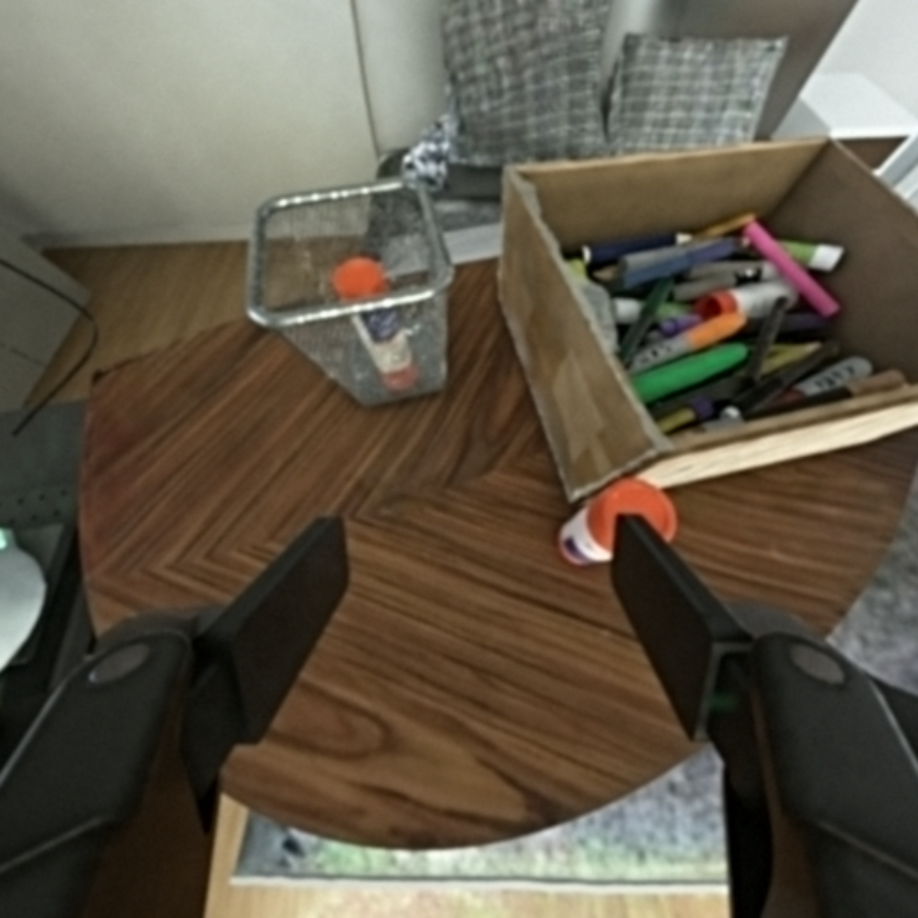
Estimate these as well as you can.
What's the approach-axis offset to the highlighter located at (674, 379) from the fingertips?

approx. 11.1 cm

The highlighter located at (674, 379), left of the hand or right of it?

right

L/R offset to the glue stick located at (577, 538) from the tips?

4.7 cm right

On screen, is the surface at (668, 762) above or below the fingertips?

below

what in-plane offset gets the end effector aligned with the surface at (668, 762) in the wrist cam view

9.3 cm right, then 15.5 cm down

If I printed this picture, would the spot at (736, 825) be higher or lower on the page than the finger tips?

lower

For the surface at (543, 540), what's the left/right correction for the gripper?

3.8 cm right

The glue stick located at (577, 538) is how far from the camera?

approx. 16.7 cm

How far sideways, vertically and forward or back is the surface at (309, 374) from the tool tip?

14.4 cm left, then 2.6 cm up, then 18.8 cm forward

